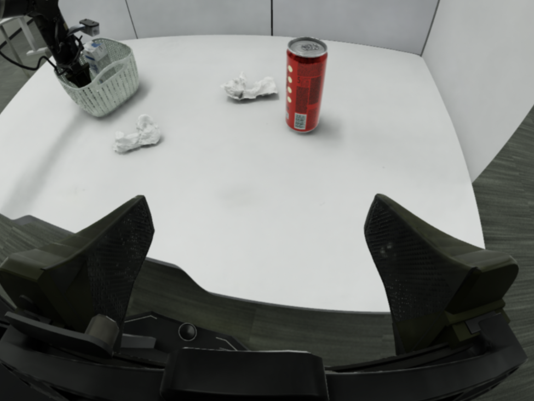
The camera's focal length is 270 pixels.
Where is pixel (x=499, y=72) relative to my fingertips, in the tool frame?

36.6 cm to the right, 7.5 cm up, 22.6 cm forward.

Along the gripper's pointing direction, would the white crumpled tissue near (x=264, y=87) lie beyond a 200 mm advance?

Yes.

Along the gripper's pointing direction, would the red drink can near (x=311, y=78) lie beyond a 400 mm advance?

No.

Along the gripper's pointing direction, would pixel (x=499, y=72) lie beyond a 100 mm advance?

Yes.

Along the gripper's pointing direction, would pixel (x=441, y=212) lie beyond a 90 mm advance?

Yes.

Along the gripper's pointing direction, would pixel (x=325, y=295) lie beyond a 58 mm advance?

Yes.

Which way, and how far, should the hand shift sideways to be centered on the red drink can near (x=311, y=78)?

6.6 cm to the right.

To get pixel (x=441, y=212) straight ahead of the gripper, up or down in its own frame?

Down.

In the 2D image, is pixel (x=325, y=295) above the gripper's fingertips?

No.

